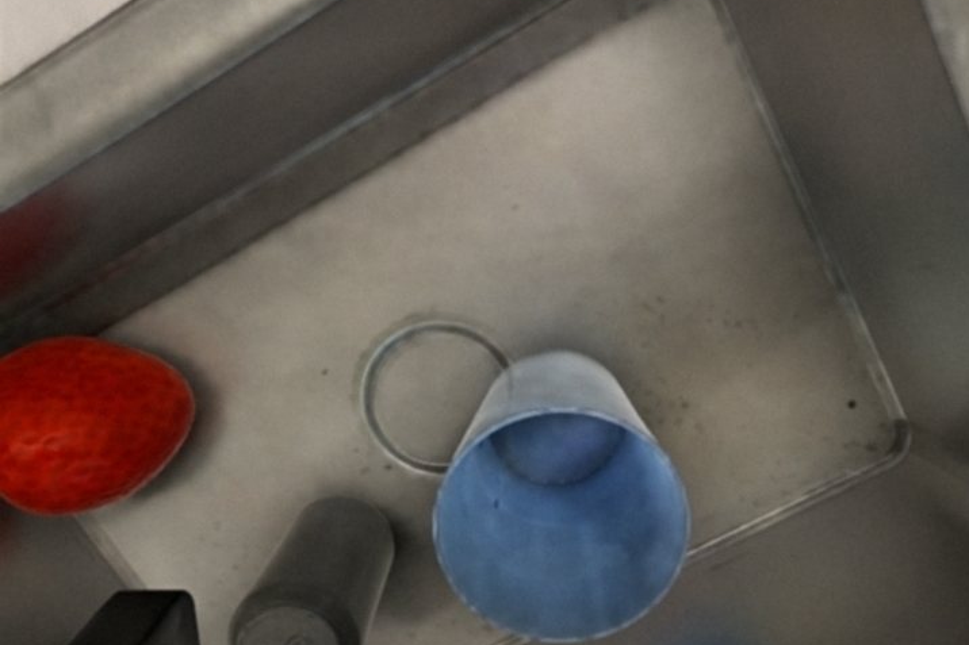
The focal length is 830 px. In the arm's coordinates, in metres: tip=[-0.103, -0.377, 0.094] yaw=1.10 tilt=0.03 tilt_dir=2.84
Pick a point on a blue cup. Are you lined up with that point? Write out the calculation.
Blue cup: pixel (604, 518)
Going straight down, the gripper lands at: (553, 370)
Gap right in the picture ~ 0.011 m
Gap up in the picture ~ -0.030 m
Picture right, in the arm's axes = (cos(yaw), sin(yaw)) = (cos(1.10), sin(1.10)) = (0.454, 0.891)
Picture up, in the arm's axes = (-sin(yaw), cos(yaw)) = (-0.891, 0.454)
Move = gap right * picture right + gap up * picture up = 0.011 * (0.454, 0.891) + (-0.030) * (-0.891, 0.454) = (0.032, -0.004) m
New position = tip + move = (-0.103, -0.377) + (0.032, -0.004) = (-0.071, -0.381) m
Distance to move = sqrt(0.032**2 + (-0.004)**2) = 0.032 m
Lined up (within 0.02 m)? 0.032 >= 0.02, so no
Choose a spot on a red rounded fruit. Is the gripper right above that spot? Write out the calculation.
Red rounded fruit: pixel (94, 434)
Going straight down, the gripper lands at: (553, 370)
Gap right in the picture ~ -0.102 m
Gap up in the picture ~ -0.007 m
Picture right, in the arm's axes = (cos(yaw), sin(yaw)) = (cos(1.10), sin(1.10)) = (0.454, 0.891)
Picture up, in the arm's axes = (-sin(yaw), cos(yaw)) = (-0.891, 0.454)
Move = gap right * picture right + gap up * picture up = -0.102 * (0.454, 0.891) + (-0.007) * (-0.891, 0.454) = (-0.040, -0.094) m
New position = tip + move = (-0.103, -0.377) + (-0.040, -0.094) = (-0.143, -0.471) m
Distance to move = sqrt((-0.040)**2 + (-0.094)**2) = 0.102 m
Lined up (within 0.02 m)? 0.102 >= 0.02, so no
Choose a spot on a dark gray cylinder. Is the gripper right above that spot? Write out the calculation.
Dark gray cylinder: pixel (318, 590)
Going straight down, the gripper lands at: (553, 370)
Gap right in the picture ~ -0.051 m
Gap up in the picture ~ -0.036 m
Picture right, in the arm's axes = (cos(yaw), sin(yaw)) = (cos(1.10), sin(1.10)) = (0.454, 0.891)
Picture up, in the arm's axes = (-sin(yaw), cos(yaw)) = (-0.891, 0.454)
Move = gap right * picture right + gap up * picture up = -0.051 * (0.454, 0.891) + (-0.036) * (-0.891, 0.454) = (0.009, -0.062) m
New position = tip + move = (-0.103, -0.377) + (0.009, -0.062) = (-0.094, -0.439) m
Distance to move = sqrt(0.009**2 + (-0.062)**2) = 0.063 m
Lined up (within 0.02 m)? 0.063 >= 0.02, so no
